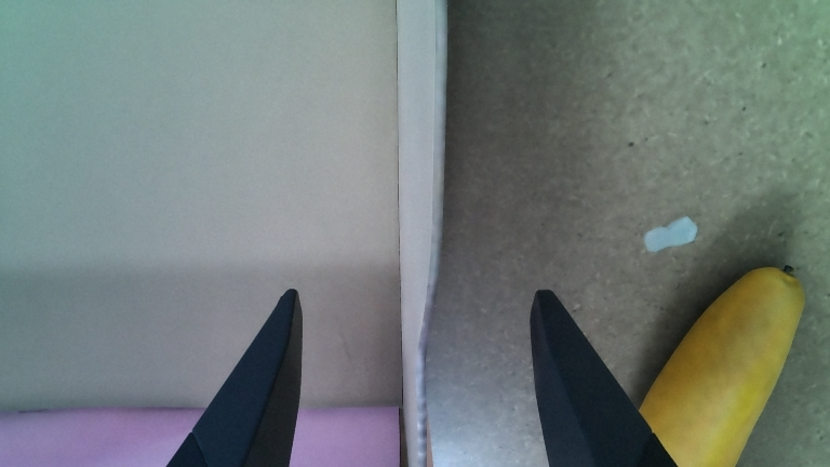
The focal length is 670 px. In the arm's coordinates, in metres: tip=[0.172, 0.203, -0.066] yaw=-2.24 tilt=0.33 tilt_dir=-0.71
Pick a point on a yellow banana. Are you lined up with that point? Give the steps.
Yellow banana: pixel (745, 321)
Spot straight below the gripper: (417, 240)
Offset right in the image ≈ 0.105 m
Offset up in the image ≈ -0.050 m
Image right, in the arm's axes = (cos(yaw), sin(yaw)) = (cos(-2.24), sin(-2.24)) = (-0.620, -0.784)
Image up, in the arm's axes = (-sin(yaw), cos(yaw)) = (0.784, -0.620)
Move = offset right × image right + offset up × image up = 0.105 × (-0.620, -0.784) + (-0.050) × (0.784, -0.620) = (-0.104, -0.051) m
Goal = tip + move = (0.172, 0.203) + (-0.104, -0.051) = (0.068, 0.152) m
Distance to move = √((-0.104)² + (-0.051)²) = 0.116 m
Lined up (within 0.02 m)? 0.116 ≥ 0.02, so no
